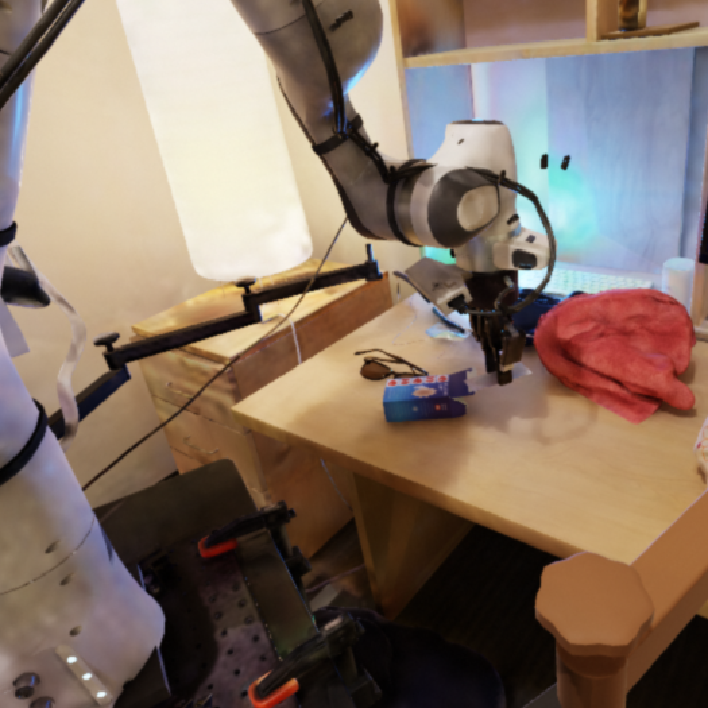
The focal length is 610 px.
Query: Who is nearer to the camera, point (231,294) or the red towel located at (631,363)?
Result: The red towel located at (631,363)
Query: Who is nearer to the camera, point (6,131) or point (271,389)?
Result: Point (6,131)
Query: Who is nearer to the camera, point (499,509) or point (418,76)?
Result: Point (499,509)
